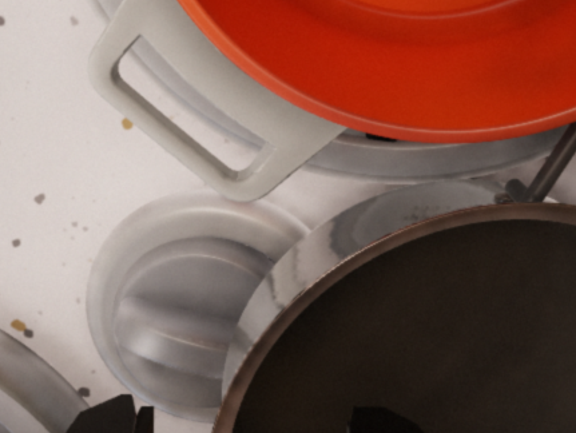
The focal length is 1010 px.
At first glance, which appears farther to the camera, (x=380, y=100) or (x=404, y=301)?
(x=404, y=301)

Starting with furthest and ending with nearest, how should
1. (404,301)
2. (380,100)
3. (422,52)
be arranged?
(404,301) → (422,52) → (380,100)

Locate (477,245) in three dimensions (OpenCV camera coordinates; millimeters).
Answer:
(36, 5, 196)

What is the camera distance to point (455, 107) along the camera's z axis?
141 millimetres

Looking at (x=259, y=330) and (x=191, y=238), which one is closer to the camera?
(x=259, y=330)

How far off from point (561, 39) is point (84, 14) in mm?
90

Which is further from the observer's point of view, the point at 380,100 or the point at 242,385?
the point at 242,385

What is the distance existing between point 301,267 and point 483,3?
54 millimetres

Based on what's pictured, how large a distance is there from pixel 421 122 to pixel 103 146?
0.09 metres

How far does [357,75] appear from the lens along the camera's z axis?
0.15 m

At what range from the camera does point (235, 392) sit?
6.48 inches

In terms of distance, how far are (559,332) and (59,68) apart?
11.3 centimetres

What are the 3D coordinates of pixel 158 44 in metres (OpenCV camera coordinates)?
(-0.017, -0.023, 0.132)

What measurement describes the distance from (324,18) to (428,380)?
0.08 meters

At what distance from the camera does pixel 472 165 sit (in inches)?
7.41

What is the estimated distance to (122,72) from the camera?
0.20 metres

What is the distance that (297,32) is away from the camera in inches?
6.02

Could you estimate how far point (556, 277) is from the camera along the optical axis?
0.20 metres

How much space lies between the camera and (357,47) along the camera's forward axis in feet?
0.52

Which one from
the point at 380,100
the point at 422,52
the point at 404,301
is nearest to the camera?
the point at 380,100

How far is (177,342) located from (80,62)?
5.8 cm

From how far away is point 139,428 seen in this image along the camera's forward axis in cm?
15.7

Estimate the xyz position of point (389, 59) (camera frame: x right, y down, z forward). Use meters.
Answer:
(0.016, -0.024, 0.158)
